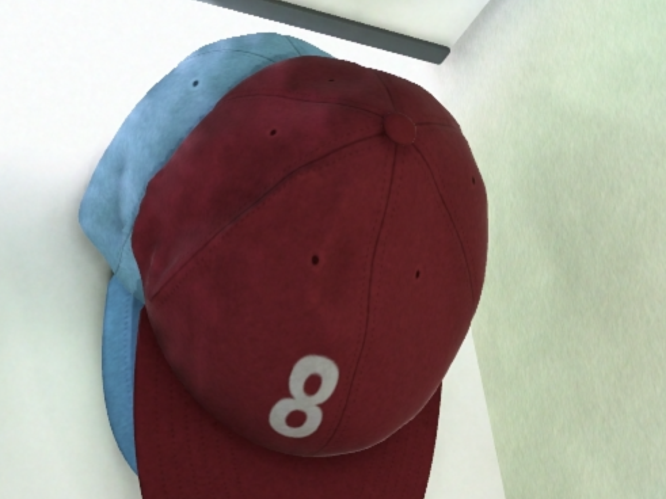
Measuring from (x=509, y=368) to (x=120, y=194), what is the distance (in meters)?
0.242

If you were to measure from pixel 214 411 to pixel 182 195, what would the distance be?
0.310ft

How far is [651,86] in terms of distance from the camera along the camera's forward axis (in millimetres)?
379

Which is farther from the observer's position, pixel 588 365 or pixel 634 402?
pixel 588 365

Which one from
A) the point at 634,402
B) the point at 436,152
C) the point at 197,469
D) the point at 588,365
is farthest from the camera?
the point at 588,365

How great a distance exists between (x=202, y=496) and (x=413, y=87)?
19.6 centimetres

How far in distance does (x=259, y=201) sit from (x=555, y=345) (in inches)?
8.42

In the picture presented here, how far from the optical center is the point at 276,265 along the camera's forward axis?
28.9 centimetres

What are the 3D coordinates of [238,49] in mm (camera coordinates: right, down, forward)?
(-45, -96, 375)

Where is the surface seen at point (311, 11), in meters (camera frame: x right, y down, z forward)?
(-0.013, -0.150, 0.492)

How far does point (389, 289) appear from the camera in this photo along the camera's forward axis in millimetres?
306

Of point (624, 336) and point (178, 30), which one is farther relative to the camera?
point (178, 30)

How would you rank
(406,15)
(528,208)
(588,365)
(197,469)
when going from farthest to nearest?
(406,15)
(528,208)
(588,365)
(197,469)

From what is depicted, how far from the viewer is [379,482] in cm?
37.1

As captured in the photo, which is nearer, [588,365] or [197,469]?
[197,469]

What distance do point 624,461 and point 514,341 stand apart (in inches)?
4.13

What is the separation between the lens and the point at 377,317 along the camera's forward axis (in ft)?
1.001

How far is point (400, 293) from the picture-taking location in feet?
1.023

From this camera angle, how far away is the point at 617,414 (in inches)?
14.85

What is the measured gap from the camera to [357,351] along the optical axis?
0.306 metres

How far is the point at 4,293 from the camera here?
385mm

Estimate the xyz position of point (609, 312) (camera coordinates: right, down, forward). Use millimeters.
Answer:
(142, 32, 389)

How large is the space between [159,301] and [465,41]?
31.7cm
